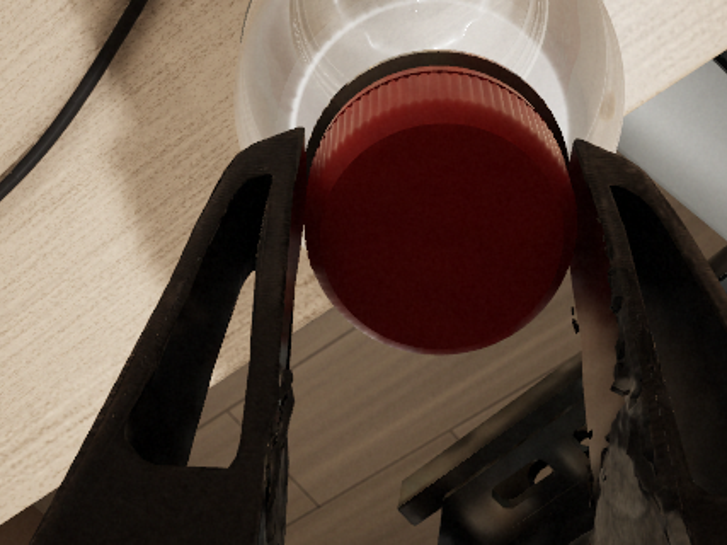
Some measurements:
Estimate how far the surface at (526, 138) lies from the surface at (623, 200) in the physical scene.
Going straight from the surface at (623, 200) to the surface at (526, 138) covers 0.5 inches.
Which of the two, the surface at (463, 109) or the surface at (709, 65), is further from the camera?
Between the surface at (463, 109) and the surface at (709, 65), the object deeper in the scene is the surface at (709, 65).
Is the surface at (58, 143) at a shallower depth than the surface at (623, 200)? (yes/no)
no
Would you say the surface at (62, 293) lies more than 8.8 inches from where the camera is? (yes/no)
yes
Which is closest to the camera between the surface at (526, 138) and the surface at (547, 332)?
Comparing the surface at (526, 138) with the surface at (547, 332), the nearer to the camera is the surface at (526, 138).
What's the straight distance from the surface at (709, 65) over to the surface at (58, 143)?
From the surface at (709, 65) to the surface at (58, 143) it is 25.2 inches.
